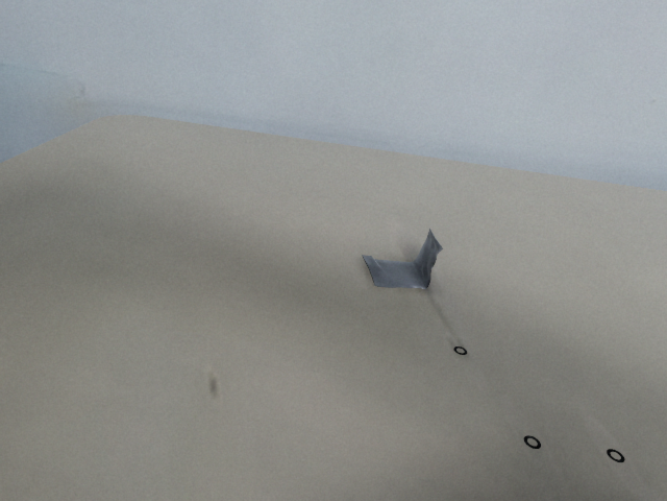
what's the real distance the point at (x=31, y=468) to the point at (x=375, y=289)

approx. 183 millimeters

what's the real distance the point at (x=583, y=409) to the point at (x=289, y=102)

approx. 498 millimeters

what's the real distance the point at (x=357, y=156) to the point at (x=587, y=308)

approx. 301 millimeters

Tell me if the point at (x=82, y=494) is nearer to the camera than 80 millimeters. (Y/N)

N

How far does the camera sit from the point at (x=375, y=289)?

approx. 308 millimeters

